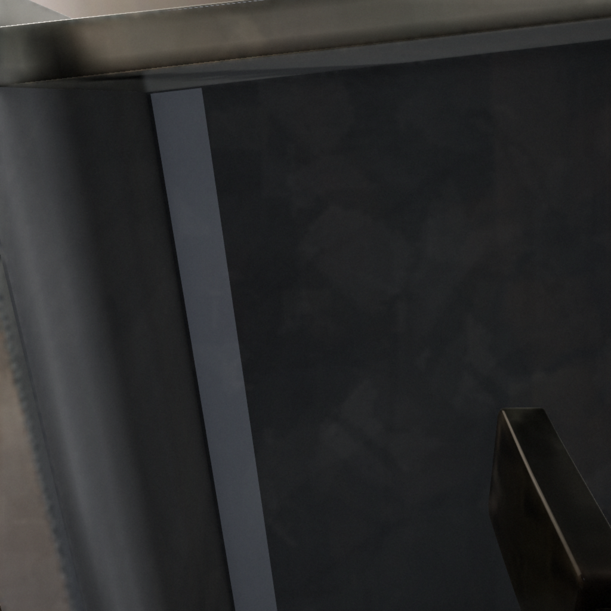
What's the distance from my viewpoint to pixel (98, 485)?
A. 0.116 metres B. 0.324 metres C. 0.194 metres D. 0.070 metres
C
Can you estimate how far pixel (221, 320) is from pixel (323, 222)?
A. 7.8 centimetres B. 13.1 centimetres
A
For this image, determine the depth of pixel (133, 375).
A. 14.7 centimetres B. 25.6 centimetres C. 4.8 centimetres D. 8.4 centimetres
B
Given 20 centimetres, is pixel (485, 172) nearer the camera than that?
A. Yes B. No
B
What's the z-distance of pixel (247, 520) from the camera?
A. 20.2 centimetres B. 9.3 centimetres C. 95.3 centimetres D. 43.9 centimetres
D
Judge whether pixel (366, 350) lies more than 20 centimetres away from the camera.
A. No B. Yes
B
